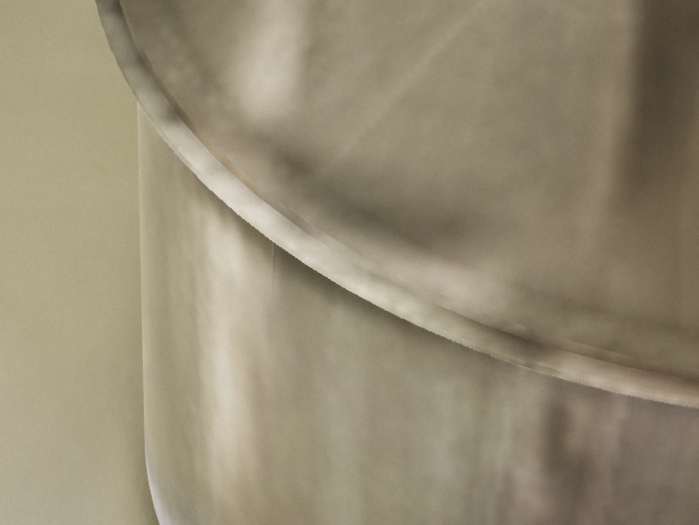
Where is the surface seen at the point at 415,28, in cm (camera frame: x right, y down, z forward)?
(0.8, -2.9, 26.1)

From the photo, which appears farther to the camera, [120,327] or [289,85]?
[120,327]

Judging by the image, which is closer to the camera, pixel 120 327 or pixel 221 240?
pixel 221 240

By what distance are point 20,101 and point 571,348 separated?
226mm

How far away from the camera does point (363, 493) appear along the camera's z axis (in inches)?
10.98

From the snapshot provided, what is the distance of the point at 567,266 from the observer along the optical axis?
245 millimetres

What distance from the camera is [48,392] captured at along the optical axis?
1.255 ft

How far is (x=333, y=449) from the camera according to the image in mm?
278

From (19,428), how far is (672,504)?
0.504 ft

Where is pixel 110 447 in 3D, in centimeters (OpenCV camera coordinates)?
(-4.2, 3.3, 37.4)

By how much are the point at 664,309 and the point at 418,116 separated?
0.04 meters

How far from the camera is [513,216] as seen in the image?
24.8cm

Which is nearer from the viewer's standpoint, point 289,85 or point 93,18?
point 289,85

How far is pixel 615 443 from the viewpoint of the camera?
0.25 m

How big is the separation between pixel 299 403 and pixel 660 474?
5.0 cm

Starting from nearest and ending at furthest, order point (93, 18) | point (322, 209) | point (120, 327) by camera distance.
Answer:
point (322, 209)
point (120, 327)
point (93, 18)

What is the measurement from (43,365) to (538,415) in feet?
0.51

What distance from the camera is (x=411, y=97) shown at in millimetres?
257

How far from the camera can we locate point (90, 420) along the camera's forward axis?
0.38 m

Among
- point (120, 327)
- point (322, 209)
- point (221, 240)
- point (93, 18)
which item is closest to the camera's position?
point (322, 209)

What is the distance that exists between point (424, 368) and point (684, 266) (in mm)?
35

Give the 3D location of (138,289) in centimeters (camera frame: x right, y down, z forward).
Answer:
(-4.0, 0.5, 40.3)

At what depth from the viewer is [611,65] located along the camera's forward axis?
25.3cm
